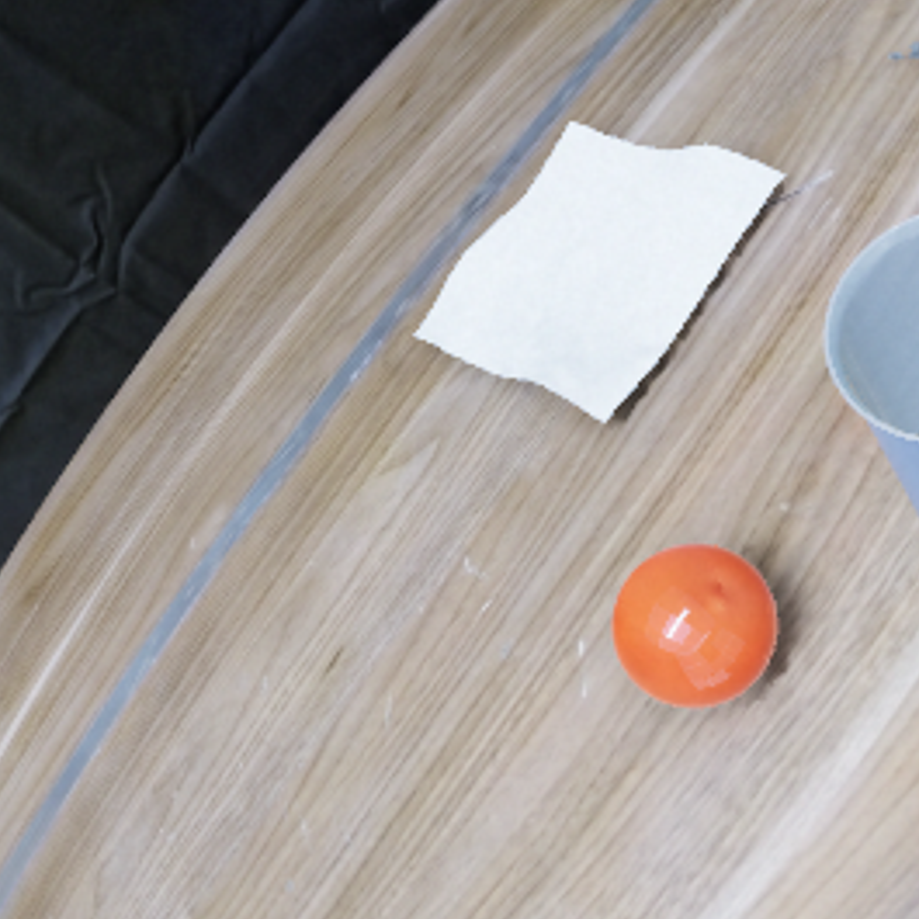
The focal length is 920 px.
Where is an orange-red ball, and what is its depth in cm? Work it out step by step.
Location: (705, 605)
Edges: (610, 625), (775, 625)
Size in pixels = 775 - 610 = 165 px
Real size ≈ 5.2 cm
Depth = focal length * real size / size in pixels = 920 * 5.2 / 165 = 29.0 cm
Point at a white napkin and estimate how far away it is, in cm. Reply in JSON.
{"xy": [594, 331], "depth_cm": 41.0}
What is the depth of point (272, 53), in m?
0.67
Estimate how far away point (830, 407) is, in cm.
34.2
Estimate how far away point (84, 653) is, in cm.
53.0
